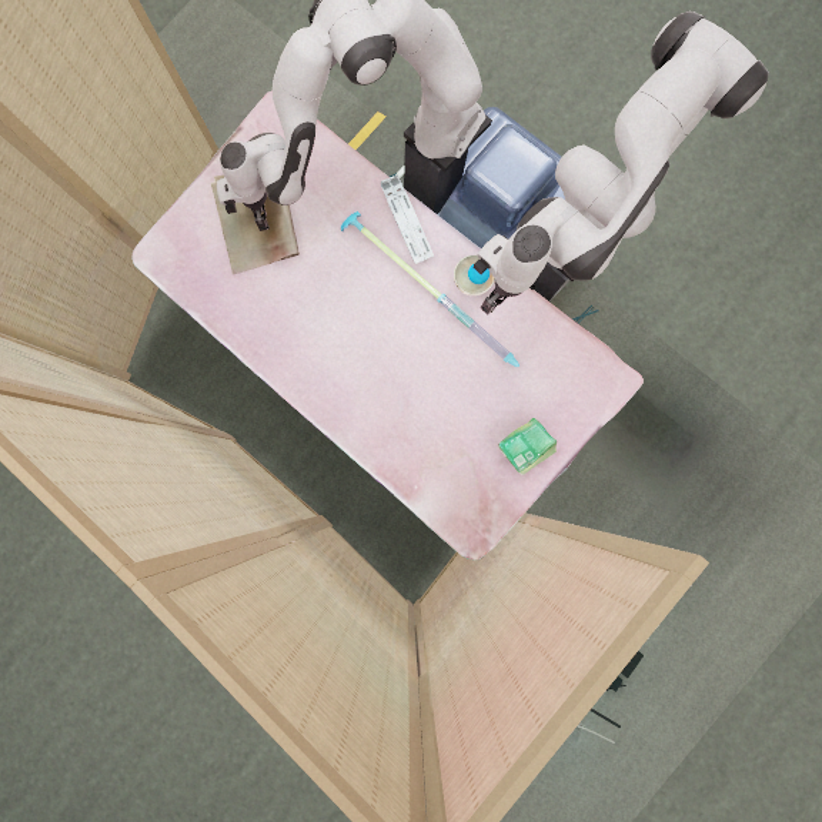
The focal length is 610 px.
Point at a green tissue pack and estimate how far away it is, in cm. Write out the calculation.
Position in the image: (534, 448)
Edges: (508, 460), (547, 432)
Size in the image = sqrt((547 - 508)^2 + (460 - 432)^2) = 48 px
Real size: about 13.4 cm
Distance from the camera = focal length * real size / size in the image = 610 * 13.4 / 48 = 170.3 cm
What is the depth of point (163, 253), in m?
1.864
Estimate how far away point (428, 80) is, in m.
1.455
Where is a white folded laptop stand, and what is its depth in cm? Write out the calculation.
Position in the image: (418, 239)
Edges: (388, 178), (424, 259)
Size in the image = sqrt((424 - 388)^2 + (259 - 178)^2) = 89 px
Real size: about 27.4 cm
Distance from the camera = focal length * real size / size in the image = 610 * 27.4 / 89 = 187.8 cm
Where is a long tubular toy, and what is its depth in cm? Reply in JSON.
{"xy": [484, 334], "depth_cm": 174.3}
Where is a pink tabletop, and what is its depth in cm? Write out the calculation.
Position in the image: (340, 350)
Edges: (301, 415), (460, 232)
Size in the image = sqrt((460 - 301)^2 + (415 - 232)^2) = 242 px
Real size: about 71.2 cm
Distance from the camera = focal length * real size / size in the image = 610 * 71.2 / 242 = 179.5 cm
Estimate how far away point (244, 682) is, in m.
0.791
